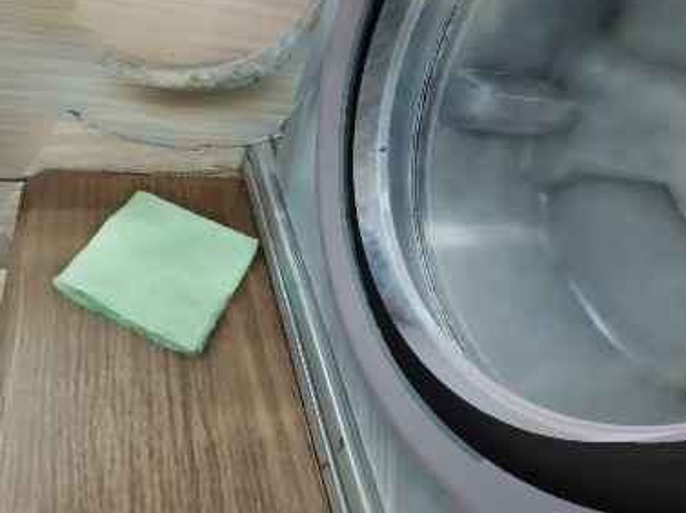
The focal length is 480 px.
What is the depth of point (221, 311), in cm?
31.2
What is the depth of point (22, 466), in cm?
23.0
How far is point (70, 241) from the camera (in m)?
0.325
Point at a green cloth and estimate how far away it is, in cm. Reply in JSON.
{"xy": [173, 268], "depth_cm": 32.7}
